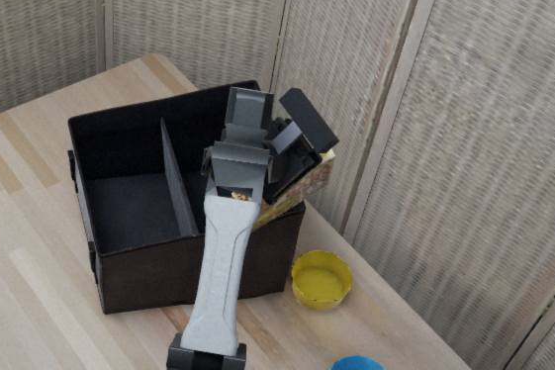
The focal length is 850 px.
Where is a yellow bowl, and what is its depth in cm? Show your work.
Position in the image: (313, 277)
Opposite edges: (321, 250), (321, 310)
Span in the image = 310 - 250 = 60 px
Physical span: about 11.8 cm
Distance = focal length * physical span / span in the image = 850 * 11.8 / 60 = 167.2 cm
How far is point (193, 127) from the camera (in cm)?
167.4
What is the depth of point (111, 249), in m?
1.612
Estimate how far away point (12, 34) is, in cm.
183.5
